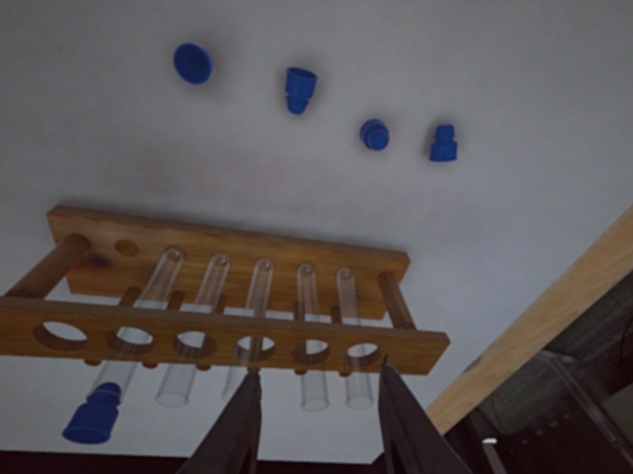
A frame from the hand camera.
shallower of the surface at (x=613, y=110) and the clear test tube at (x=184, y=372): The clear test tube at (x=184, y=372)
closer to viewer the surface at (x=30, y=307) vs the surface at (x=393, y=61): The surface at (x=30, y=307)
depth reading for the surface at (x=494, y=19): 0.153 meters
